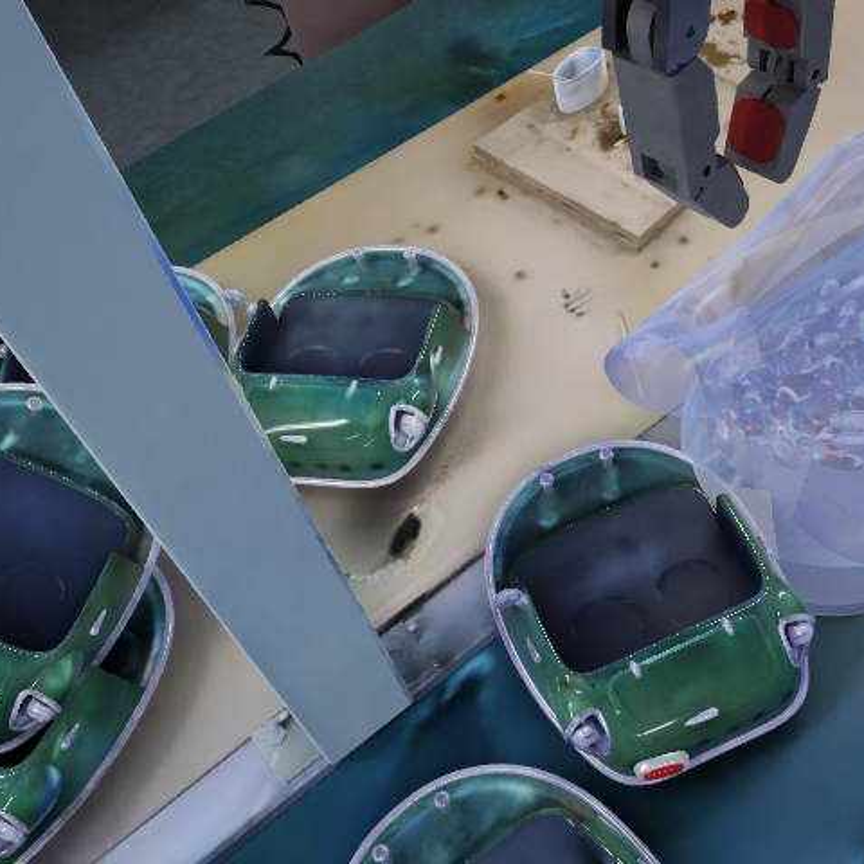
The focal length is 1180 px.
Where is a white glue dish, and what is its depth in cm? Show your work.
Location: (580, 63)
Endpoints: (576, 50), (585, 105)
Apparent size = √((585 - 576)² + (105 - 50)²) = 56 px
True size ≈ 4.0 cm
Depth = focal length × true size / apparent size = 1180 × 4.0 / 56 = 84.3 cm
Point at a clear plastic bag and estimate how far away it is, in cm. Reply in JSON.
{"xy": [760, 386], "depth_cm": 56.7}
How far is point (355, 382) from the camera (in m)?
0.643
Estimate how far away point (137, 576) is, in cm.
59.6
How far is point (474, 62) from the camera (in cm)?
91.8
